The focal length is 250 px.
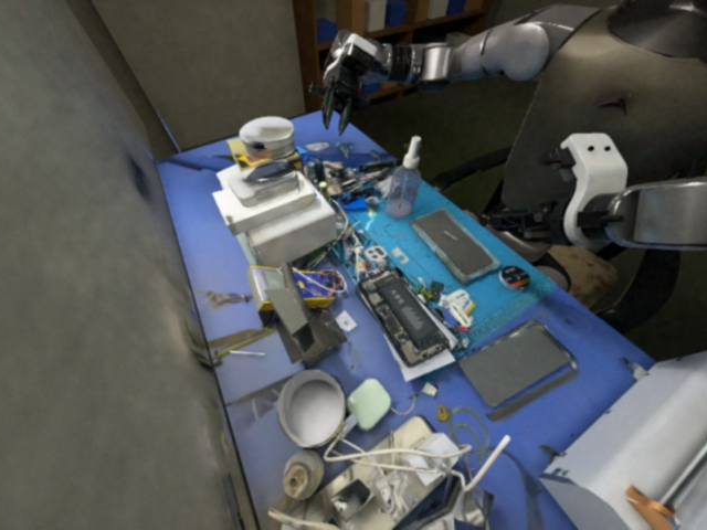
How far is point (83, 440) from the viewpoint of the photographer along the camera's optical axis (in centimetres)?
14.1

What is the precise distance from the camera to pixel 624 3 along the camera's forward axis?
323 millimetres

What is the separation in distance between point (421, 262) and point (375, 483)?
35.5cm

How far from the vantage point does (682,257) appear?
1.520m

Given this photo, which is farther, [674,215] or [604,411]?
[604,411]

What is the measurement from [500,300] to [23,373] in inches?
21.88

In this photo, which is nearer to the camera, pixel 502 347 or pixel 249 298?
pixel 502 347

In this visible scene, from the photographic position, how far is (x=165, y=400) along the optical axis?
0.769 feet

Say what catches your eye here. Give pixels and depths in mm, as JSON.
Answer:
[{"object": "screen", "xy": [516, 353], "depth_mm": 408}, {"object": "mottled grey rectangular slab", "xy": [439, 253], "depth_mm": 510}, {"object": "black cutting wire spool", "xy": [506, 277], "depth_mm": 481}]

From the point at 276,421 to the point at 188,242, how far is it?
0.410 meters

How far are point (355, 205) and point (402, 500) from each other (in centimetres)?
49.3

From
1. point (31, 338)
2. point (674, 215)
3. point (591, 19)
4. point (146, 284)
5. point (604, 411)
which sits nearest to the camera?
point (31, 338)

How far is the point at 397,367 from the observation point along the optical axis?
15.56 inches

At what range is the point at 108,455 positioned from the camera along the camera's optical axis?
0.152 metres

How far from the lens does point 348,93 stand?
43.5cm

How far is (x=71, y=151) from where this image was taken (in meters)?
0.276

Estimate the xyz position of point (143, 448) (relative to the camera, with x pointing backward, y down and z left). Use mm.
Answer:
(-181, 142, 164)

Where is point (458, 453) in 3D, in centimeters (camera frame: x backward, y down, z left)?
(-23.1, 16.8, -9.2)
